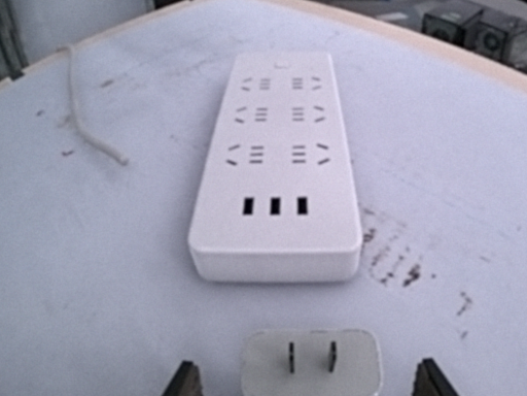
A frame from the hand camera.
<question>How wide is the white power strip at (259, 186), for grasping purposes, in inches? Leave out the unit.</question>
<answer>3.3</answer>
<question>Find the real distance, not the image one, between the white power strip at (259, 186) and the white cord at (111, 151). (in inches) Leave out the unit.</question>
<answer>4.9</answer>
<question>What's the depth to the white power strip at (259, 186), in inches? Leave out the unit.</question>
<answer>8.0</answer>
